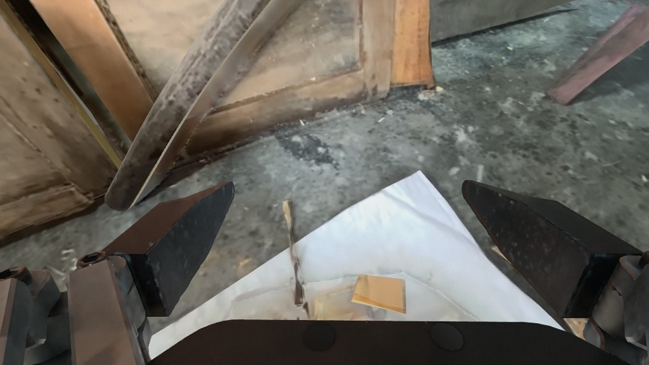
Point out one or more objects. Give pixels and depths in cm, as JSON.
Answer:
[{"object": "twisted brown strip", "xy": [297, 301], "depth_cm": 27.6}, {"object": "long dark bar", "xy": [146, 147], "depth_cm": 30.4}, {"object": "pale tan wood block", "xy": [369, 285], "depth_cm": 27.2}]

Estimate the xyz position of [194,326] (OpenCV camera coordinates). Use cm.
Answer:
(-13.9, 15.4, 29.1)

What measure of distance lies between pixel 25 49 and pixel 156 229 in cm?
32.2

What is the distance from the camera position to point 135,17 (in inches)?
10.81

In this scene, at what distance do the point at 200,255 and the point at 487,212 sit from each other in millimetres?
103

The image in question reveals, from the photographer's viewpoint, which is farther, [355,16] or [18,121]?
[355,16]

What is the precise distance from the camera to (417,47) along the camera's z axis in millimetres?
423

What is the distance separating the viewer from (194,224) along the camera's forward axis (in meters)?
0.086

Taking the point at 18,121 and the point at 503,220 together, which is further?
the point at 18,121

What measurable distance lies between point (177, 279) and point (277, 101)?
0.339 meters

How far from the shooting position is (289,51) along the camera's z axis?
35.5 centimetres

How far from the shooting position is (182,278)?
0.258 feet

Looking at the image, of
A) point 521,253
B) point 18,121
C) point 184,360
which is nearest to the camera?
point 184,360

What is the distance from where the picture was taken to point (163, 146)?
1.024 feet

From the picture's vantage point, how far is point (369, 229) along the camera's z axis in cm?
34.9

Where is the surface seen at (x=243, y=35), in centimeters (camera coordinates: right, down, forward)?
(-8.4, -15.1, 28.1)

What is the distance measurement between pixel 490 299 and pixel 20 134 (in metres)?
0.545

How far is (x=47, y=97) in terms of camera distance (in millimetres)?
280
